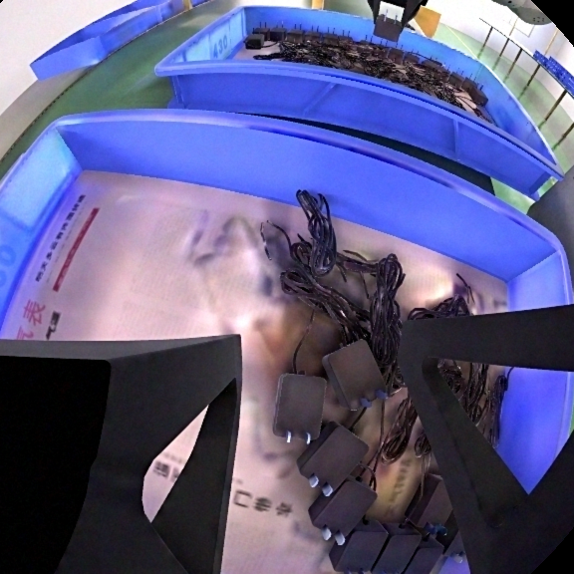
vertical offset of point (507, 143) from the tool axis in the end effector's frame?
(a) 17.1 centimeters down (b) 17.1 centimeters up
b
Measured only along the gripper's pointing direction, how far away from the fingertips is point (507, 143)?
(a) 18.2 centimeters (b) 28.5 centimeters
a
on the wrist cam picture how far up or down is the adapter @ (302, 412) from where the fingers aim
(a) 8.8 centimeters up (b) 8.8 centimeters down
b
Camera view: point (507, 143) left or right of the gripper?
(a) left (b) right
b
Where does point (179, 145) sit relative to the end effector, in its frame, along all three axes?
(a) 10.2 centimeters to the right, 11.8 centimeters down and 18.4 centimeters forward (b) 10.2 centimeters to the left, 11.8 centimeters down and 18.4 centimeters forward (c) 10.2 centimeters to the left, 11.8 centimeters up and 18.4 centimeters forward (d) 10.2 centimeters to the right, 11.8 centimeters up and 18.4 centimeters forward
c
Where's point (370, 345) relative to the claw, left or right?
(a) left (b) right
b
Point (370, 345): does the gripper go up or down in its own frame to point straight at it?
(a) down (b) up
a
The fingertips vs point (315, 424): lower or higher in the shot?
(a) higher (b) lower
a
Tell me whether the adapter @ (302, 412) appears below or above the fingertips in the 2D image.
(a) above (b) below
b
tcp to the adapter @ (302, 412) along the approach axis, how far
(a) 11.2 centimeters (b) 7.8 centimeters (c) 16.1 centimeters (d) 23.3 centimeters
b
